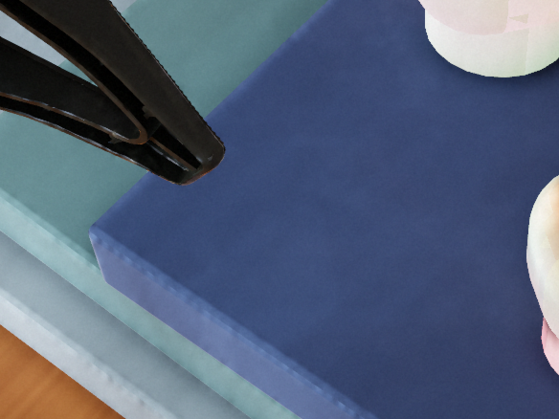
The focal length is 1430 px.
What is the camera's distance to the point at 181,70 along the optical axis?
1.390 ft

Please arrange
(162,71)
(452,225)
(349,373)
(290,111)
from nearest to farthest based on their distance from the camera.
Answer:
(162,71)
(349,373)
(452,225)
(290,111)

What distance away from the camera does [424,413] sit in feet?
1.057

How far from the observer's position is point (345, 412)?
327 millimetres

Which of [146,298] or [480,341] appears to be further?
[146,298]

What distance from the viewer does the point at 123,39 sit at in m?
0.248

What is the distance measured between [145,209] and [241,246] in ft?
0.091

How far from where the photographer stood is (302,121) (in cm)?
37.5

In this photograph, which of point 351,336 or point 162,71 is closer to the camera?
point 162,71

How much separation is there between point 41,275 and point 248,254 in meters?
0.088

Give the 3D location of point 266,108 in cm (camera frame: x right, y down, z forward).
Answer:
(-0.3, -2.7, 37.9)

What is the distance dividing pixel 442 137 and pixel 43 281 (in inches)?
4.94

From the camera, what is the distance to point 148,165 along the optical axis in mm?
272

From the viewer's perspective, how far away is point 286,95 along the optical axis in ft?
1.251

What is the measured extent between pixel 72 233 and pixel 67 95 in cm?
12.7

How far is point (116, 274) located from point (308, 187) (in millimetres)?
54

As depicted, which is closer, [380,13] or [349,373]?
[349,373]

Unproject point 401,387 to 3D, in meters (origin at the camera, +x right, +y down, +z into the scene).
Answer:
(0.028, 0.041, 0.327)

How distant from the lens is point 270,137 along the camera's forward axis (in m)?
0.373

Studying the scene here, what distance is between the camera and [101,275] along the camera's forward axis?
0.385 metres

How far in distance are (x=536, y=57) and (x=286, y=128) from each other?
6.8cm

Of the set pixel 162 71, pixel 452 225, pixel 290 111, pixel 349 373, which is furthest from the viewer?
pixel 290 111

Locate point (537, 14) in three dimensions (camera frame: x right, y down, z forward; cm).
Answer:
(6.4, -4.8, 35.2)
